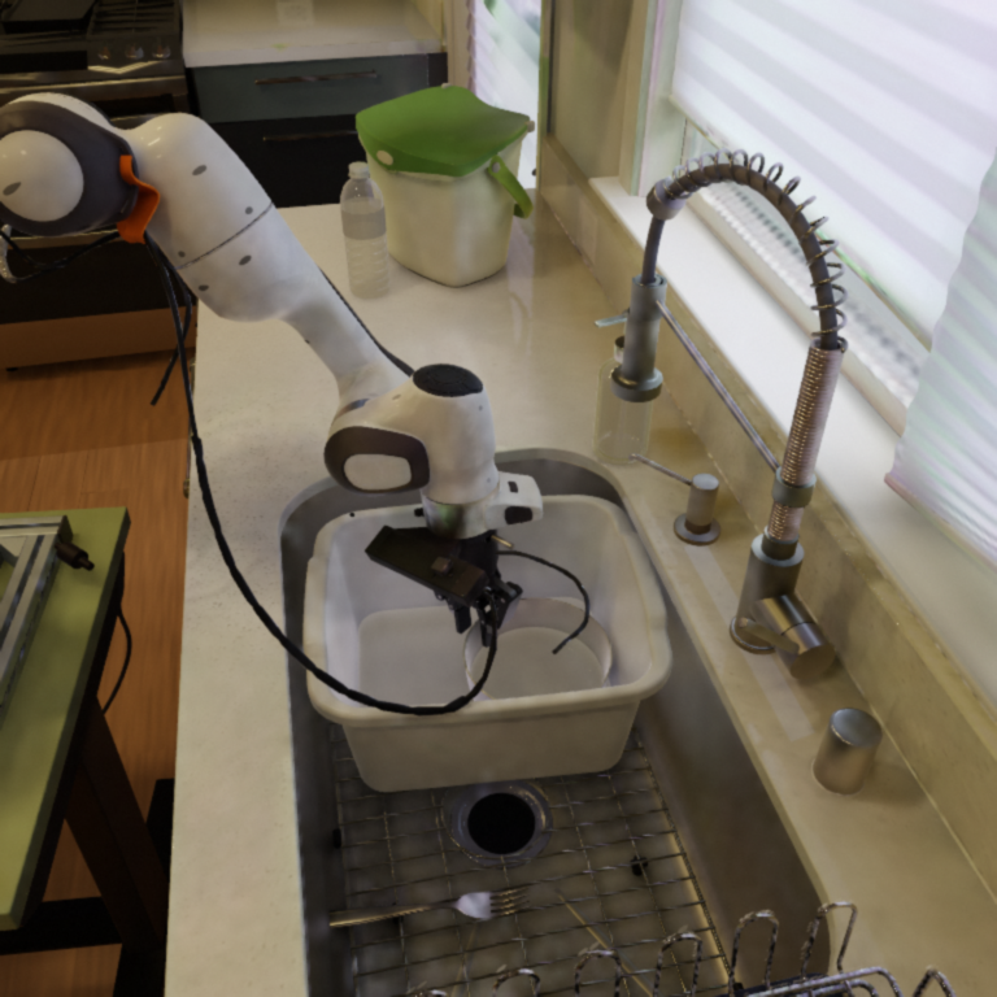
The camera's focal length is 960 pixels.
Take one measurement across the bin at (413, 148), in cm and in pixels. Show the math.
Actual span ≈ 31.9 cm
Edge pixels: (435, 87), (485, 278)
Apparent span = √((485 − 435)² + (278 − 87)²) = 197 px
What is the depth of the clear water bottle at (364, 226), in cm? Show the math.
Actual span ≈ 17.9 cm
Edge pixels: (359, 179), (372, 298)
Apparent span = √((372 − 359)² + (298 − 179)²) = 120 px
Distance = focal length × actual span ÷ apparent span = 960 × 17.9 ÷ 120 = 143.2 cm
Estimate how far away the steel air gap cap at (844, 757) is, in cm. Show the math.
Actual span ≈ 7.7 cm
Edge pixels: (832, 794), (860, 710)
Apparent span = √((860 − 832)² + (794 − 710)²) = 89 px
Distance = focal length × actual span ÷ apparent span = 960 × 7.7 ÷ 89 = 83.1 cm
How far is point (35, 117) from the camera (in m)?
0.740
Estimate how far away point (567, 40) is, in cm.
162.2
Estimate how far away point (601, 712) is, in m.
0.982
